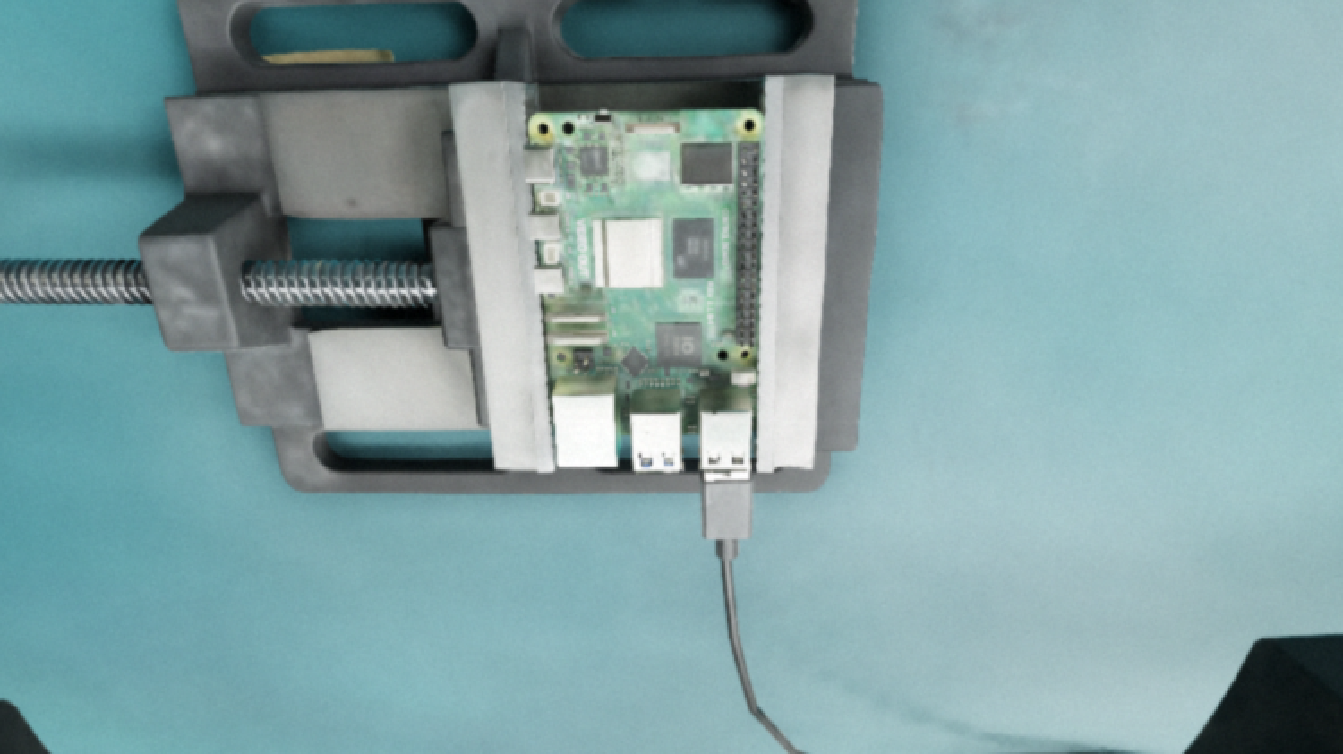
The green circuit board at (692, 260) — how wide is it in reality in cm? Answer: Something like 5.6 cm.
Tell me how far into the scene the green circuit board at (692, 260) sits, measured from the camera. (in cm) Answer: About 20.0 cm.
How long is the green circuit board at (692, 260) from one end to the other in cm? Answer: I'd say 8.9 cm.
